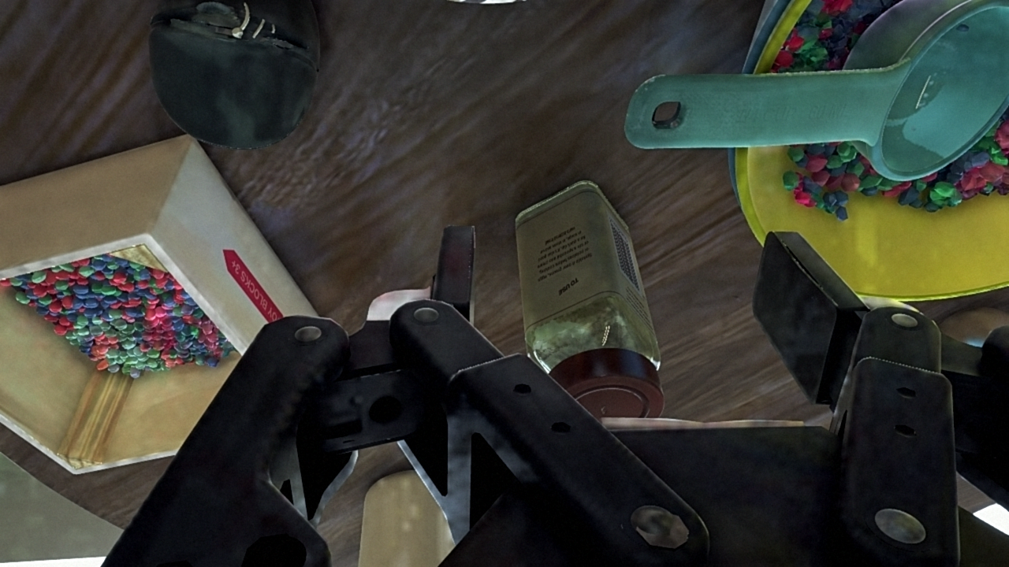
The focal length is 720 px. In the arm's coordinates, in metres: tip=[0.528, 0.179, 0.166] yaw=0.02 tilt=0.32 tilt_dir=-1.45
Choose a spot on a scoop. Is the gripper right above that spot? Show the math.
Scoop: pixel (899, 85)
Going straight down, the gripper lands at: (555, 4)
Gap right in the image ≈ 0.094 m
Gap up in the image ≈ 0.010 m (measured parallel to the ground, though from here the point appears below the landing spot)
Image right, in the arm's axes = (cos(yaw), sin(yaw)) = (cos(0.02), sin(0.02)) = (1.000, 0.020)
Image up, in the arm's axes = (-sin(yaw), cos(yaw)) = (-0.020, 1.000)
Move = gap right × image right + gap up × image up = 0.094 × (1.000, 0.020) + 0.010 × (-0.020, 1.000) = (0.094, 0.012) m
Target = tip + move = (0.528, 0.179) + (0.094, 0.012) = (0.622, 0.191) m
Distance to move = √(0.094² + 0.012²) = 0.095 m
Lined up (within 0.02 m)? 0.095 ≥ 0.02, so no
